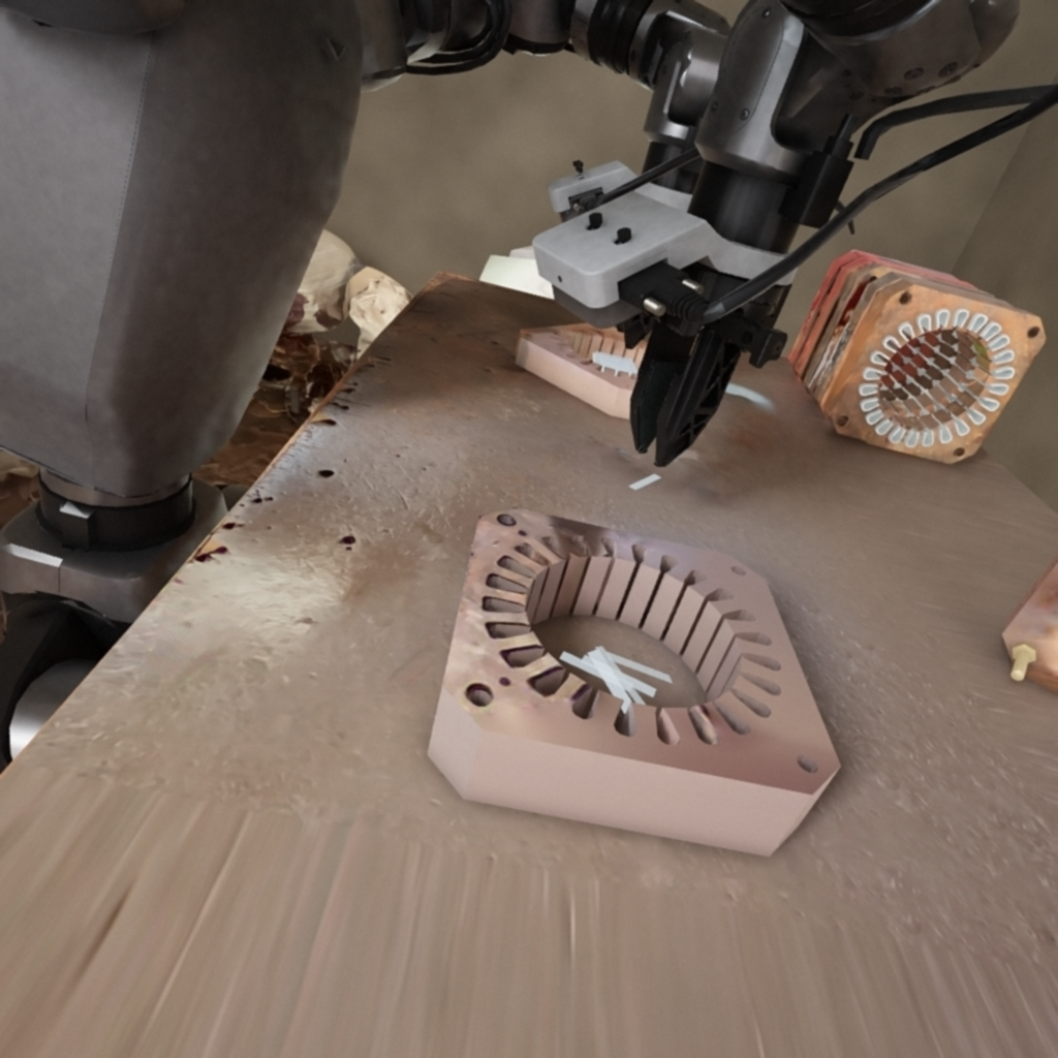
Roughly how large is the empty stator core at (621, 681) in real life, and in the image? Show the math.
Actual span ≈ 12.9 cm
Opposite edges: (450, 644), (824, 725)
Span in the image = √((824 - 450)² + (725 - 644)²) = 383 px
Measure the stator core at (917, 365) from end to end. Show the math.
Actual span ≈ 13.5 cm
Opposite edges: (856, 336), (1004, 407)
Span in the image = √((1004 - 856)² + (407 - 336)²) = 164 px
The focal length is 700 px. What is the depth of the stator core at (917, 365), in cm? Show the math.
Depth = focal length · actual span / span in the image = 700 · 13.5 / 164 = 57.6 cm
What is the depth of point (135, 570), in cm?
43.3
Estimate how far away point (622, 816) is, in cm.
21.7
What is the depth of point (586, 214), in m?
0.298
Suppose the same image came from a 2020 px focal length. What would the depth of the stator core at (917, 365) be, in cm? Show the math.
Depth = focal length · actual span / span in the image = 2020 · 13.5 / 164 = 166.3 cm
